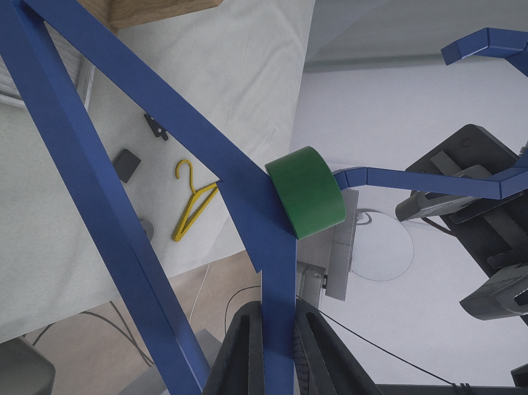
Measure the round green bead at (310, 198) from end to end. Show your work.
Actual size ≈ 2.2 cm
Edges: (290, 153), (325, 229)
Apparent size = sqrt((325 - 290)^2 + (229 - 153)^2) = 84 px
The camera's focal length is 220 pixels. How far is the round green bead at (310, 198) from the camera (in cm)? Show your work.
Depth = focal length * actual size / apparent size = 220 * 2.2 / 84 = 5.8 cm
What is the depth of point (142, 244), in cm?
6.5
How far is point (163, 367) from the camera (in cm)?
6.3
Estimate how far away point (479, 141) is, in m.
0.13
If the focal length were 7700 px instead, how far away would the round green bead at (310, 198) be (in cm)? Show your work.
Depth = focal length * actual size / apparent size = 7700 * 2.2 / 84 = 201.7 cm
